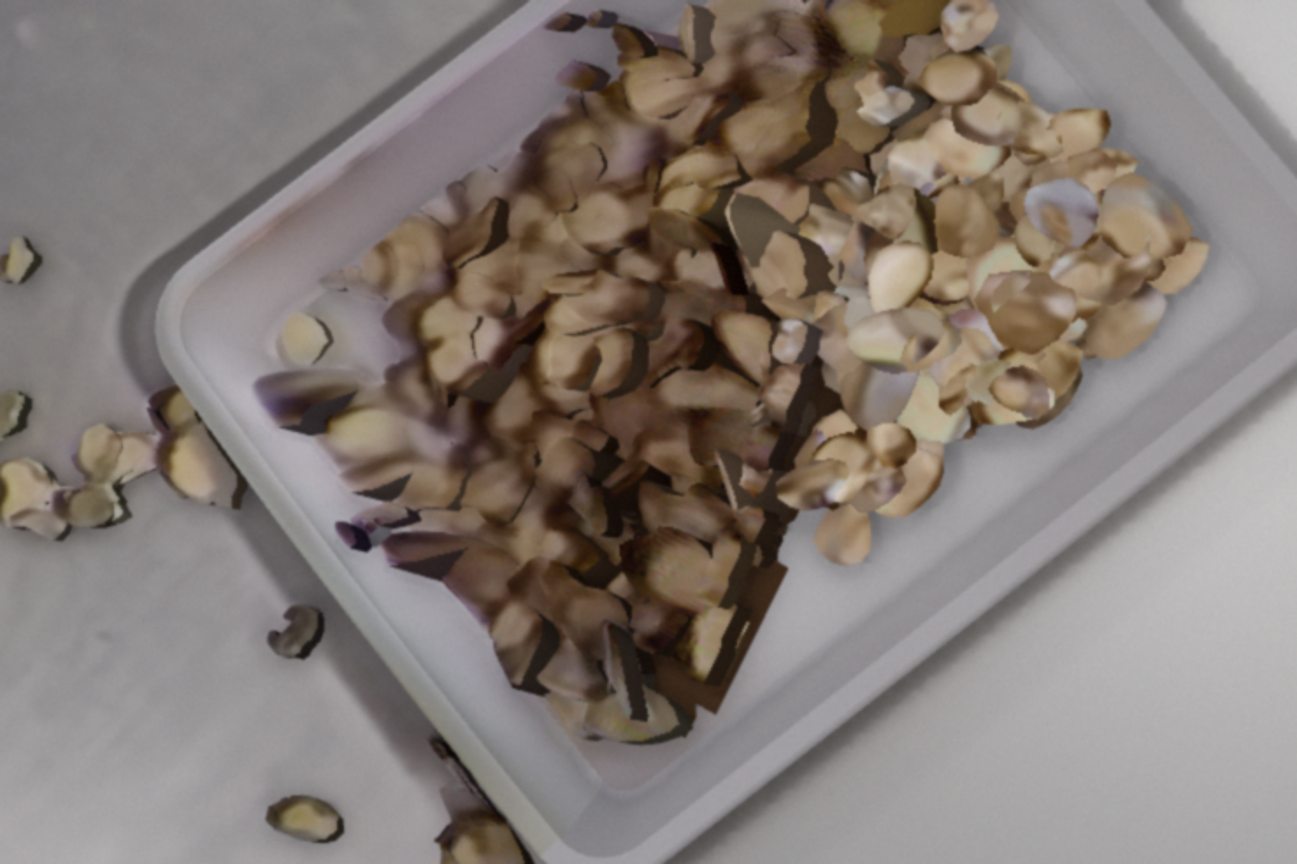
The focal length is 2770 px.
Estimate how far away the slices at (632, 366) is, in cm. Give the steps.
Physical size ≈ 21.8 cm
Endpoints: (400, 569), (1003, 44)
Apparent size = √((1003 - 400)² + (569 - 44)²) = 800 px
Depth = focal length · physical size / apparent size = 2770 · 21.8 / 800 = 75.5 cm
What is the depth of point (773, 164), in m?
0.763
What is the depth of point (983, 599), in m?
0.727
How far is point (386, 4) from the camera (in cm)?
78.9
